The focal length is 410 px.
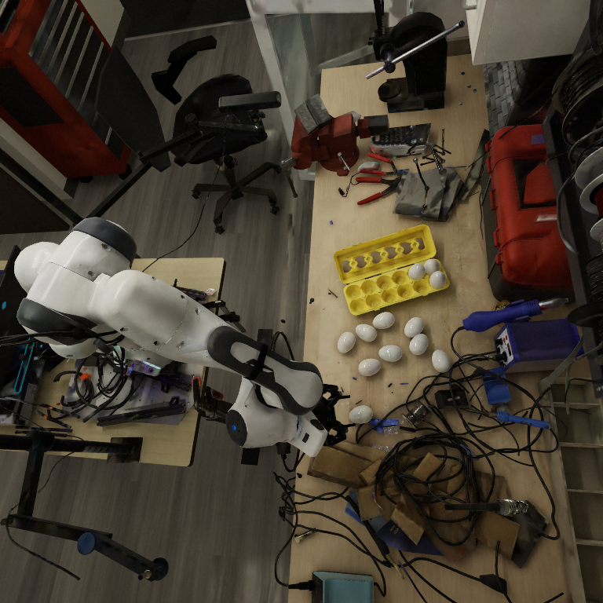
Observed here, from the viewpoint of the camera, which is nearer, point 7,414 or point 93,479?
point 7,414

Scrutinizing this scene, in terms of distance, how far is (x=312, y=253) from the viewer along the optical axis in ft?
4.346

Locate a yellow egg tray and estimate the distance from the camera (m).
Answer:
[389, 293], 1.209 m

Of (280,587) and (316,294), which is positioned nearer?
(316,294)

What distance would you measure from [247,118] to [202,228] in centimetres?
74.9

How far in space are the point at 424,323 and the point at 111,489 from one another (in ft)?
6.066

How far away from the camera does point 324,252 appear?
51.89 inches

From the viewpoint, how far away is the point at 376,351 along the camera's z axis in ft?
3.824

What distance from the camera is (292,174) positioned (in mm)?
2645

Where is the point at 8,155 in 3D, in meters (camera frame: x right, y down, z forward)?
(-0.724, -0.359, 1.015)

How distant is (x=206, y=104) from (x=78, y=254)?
196.2 cm

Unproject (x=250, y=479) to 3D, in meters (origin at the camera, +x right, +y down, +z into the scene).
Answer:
(-0.245, 0.861, 1.990)

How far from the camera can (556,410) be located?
102.3cm

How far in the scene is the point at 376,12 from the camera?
1188 mm

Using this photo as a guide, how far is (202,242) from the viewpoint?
8.459 ft

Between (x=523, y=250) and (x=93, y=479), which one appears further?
(x=93, y=479)

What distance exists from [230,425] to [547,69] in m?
1.116

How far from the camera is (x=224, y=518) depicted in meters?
1.947
